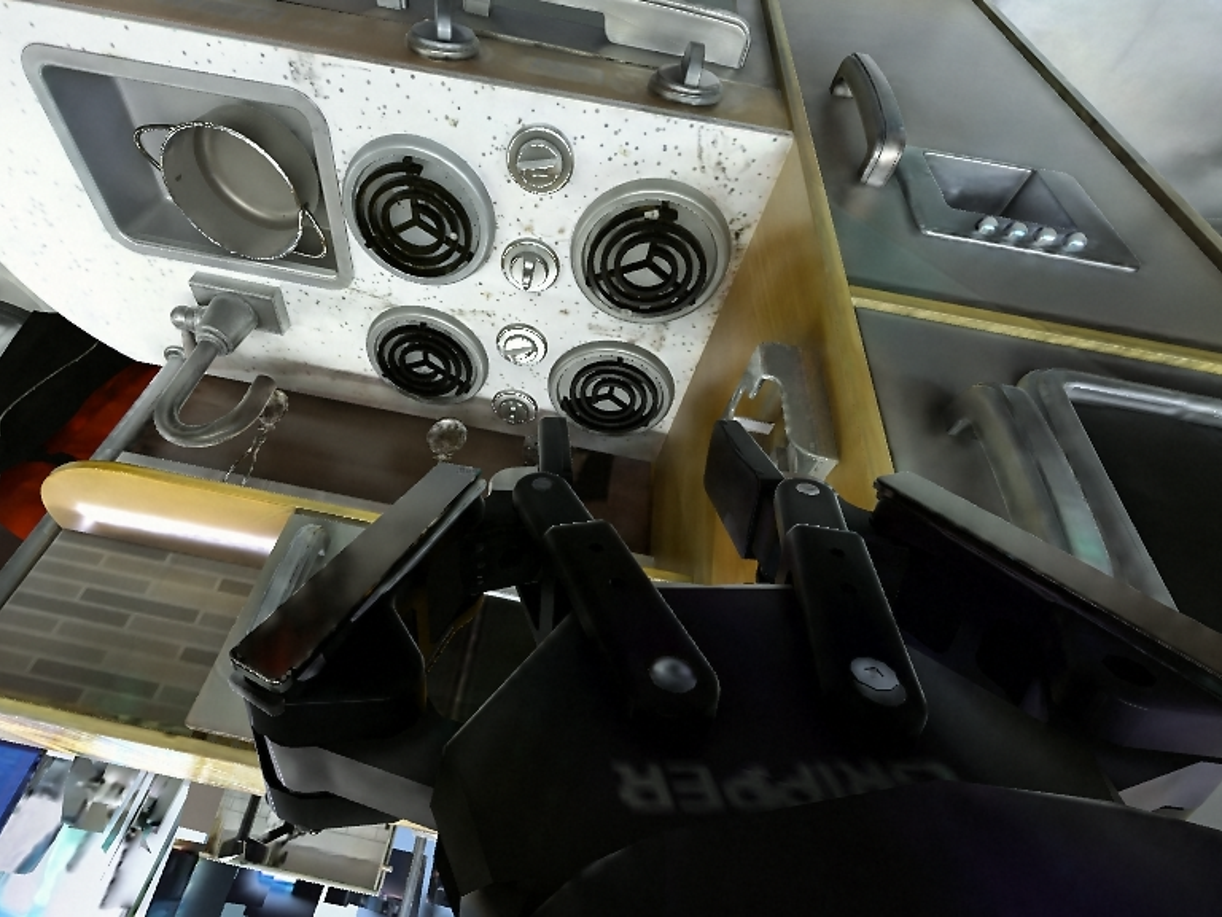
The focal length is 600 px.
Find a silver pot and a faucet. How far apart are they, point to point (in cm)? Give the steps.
Silver pot: pixel (244, 190), depth ≈ 61.0 cm
Faucet: pixel (223, 432), depth ≈ 51.4 cm
Gap in the image plane ≈ 25.2 cm
Depth gap = 61.0 - 51.4 = 9.6 cm
Straight-line distance = sqrt(gap in the image plane^2 + depth gap^2) = sqrt(25.2^2 + 9.6^2) = 27.0 cm
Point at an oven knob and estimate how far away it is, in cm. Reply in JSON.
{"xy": [689, 77], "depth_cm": 43.6}
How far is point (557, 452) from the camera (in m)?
0.144
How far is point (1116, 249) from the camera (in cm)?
37.6
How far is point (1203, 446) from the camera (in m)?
0.272
